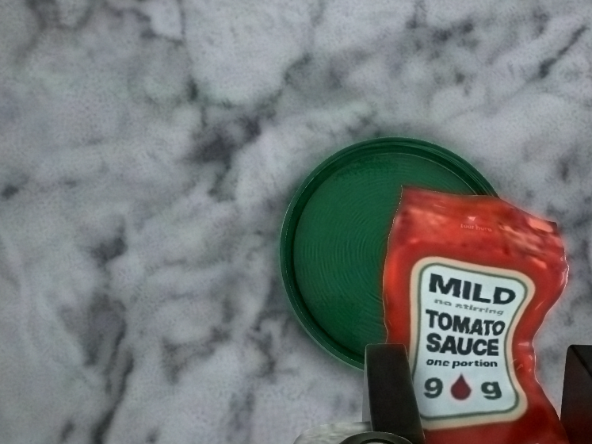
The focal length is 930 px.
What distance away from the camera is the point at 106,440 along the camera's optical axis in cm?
31.5

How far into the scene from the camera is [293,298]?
0.32 metres

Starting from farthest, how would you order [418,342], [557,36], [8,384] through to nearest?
[557,36] → [8,384] → [418,342]

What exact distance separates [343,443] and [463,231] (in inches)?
2.95

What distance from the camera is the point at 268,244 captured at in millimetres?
335

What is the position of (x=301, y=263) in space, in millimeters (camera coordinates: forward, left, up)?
(331, -2, -15)

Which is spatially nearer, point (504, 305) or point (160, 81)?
point (504, 305)

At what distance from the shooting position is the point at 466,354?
0.563ft

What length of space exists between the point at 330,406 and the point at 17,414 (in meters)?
0.11

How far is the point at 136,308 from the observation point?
32.5cm

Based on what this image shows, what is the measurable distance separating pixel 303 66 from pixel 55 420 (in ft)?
0.51

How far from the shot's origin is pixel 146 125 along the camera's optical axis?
0.34 meters

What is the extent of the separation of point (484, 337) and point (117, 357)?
6.99 inches

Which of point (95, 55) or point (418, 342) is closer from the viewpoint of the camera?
point (418, 342)

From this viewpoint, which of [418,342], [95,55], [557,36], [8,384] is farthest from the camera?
[557,36]

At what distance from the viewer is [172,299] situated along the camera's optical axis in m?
0.33

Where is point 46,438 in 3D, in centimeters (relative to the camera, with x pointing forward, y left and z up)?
(31.3, 8.4, -7.2)

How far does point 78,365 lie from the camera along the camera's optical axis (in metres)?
0.32

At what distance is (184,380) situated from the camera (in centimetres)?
32.2

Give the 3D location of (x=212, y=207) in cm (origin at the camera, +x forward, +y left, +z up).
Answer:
(33.5, 3.0, 0.5)

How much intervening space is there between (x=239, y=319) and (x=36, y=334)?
0.227 ft

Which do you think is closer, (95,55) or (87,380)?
(87,380)
